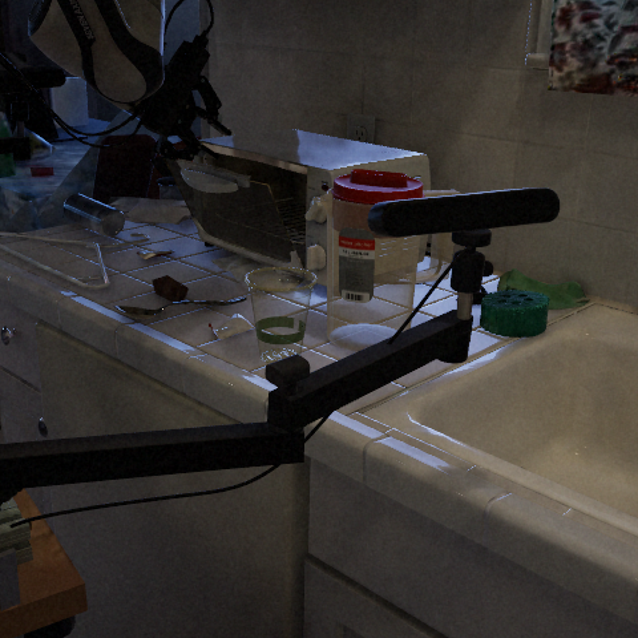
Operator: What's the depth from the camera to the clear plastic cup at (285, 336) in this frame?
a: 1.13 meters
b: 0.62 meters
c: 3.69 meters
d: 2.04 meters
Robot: a
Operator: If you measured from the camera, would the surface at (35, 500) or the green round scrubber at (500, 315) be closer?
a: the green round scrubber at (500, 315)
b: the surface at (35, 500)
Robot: a
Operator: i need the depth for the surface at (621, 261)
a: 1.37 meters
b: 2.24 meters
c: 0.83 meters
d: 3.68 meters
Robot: a
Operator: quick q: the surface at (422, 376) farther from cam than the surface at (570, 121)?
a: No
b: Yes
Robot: a
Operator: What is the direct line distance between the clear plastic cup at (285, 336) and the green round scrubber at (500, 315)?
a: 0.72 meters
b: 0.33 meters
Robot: b
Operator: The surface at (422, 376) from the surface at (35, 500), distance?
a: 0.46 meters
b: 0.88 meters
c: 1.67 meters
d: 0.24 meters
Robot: b
